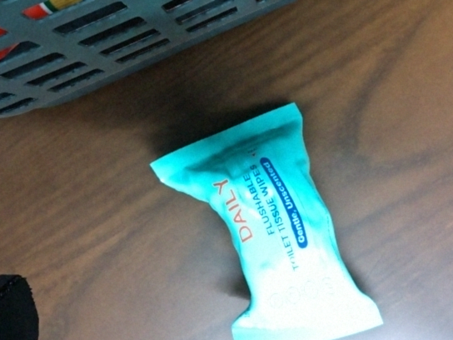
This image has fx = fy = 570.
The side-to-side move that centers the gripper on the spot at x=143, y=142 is 3.0 inches to the left.
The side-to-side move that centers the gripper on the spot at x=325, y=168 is 1.1 inches to the right.
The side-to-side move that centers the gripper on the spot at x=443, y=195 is 3.6 inches to the right.
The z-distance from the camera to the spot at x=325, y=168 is 12.6 inches.
